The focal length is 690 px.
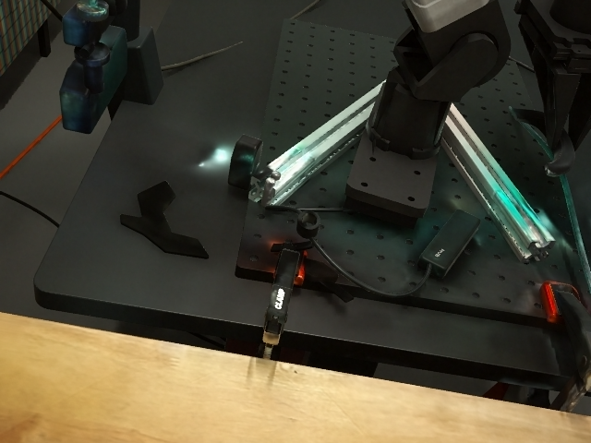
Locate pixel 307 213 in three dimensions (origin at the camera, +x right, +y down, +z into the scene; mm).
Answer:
(9, -6, 509)

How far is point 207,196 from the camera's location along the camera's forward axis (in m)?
0.60

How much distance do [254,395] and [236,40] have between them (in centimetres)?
50.4

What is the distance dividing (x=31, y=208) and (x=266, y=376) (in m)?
1.28

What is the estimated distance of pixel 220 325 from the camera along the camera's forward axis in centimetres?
50.1

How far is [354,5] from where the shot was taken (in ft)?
3.19

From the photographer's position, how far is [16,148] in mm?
1770

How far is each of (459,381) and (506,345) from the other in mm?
976

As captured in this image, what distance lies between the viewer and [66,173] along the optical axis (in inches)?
68.20

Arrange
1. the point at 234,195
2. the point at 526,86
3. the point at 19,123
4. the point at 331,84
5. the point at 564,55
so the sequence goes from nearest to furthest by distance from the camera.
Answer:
the point at 564,55, the point at 234,195, the point at 331,84, the point at 526,86, the point at 19,123

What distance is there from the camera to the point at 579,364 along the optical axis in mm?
484

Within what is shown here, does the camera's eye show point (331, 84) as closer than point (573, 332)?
No

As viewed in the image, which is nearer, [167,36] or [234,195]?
[234,195]

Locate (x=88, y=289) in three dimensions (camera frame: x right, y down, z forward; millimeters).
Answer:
(-150, 49, 499)

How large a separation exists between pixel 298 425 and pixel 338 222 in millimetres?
193

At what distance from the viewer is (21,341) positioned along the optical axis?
45.8cm

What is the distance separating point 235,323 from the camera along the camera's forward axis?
0.50 m
